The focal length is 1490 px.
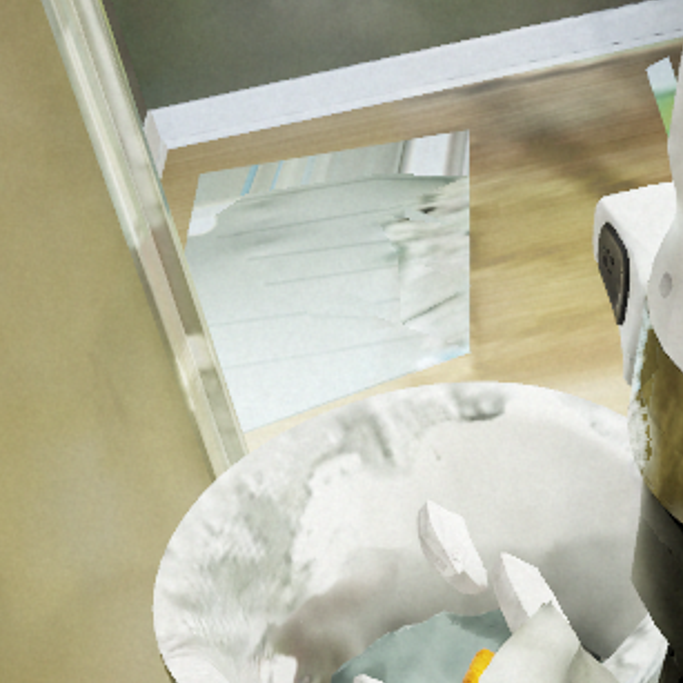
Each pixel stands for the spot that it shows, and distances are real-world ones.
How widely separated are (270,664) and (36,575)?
1.207 feet

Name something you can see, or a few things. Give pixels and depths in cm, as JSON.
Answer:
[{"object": "white elongated scrap", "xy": [459, 570], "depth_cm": 75.2}]

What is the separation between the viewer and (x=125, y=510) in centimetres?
142.0

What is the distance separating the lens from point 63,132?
1446 millimetres

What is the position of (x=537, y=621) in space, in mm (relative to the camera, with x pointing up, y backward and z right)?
(-103, -552, 72)

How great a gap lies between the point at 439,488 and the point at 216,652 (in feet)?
0.601

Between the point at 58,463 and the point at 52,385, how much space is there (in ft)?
0.229

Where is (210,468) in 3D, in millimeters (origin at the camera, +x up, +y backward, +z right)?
(-151, -1770, -156)

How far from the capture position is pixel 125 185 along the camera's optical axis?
160.0cm

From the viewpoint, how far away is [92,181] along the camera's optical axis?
4.968ft

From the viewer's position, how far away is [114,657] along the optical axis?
4.287ft

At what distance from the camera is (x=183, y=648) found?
0.739m

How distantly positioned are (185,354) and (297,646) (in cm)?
88.6

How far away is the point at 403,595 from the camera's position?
36.00 inches

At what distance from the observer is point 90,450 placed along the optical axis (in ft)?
4.418
